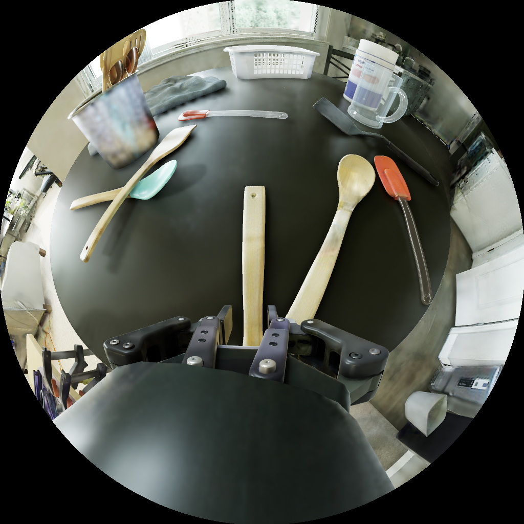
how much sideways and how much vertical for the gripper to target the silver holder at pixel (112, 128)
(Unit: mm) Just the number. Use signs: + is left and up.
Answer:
228, 259
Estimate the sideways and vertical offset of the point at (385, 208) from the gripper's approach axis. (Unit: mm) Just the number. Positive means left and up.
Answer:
-192, 123
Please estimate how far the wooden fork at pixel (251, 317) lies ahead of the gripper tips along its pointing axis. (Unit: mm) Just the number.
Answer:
11
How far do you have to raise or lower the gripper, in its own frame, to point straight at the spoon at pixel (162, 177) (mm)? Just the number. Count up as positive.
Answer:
161
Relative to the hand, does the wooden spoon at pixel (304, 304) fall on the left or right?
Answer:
right
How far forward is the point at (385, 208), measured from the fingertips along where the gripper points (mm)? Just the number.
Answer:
66
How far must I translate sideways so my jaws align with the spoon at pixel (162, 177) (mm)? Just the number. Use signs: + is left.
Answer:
127
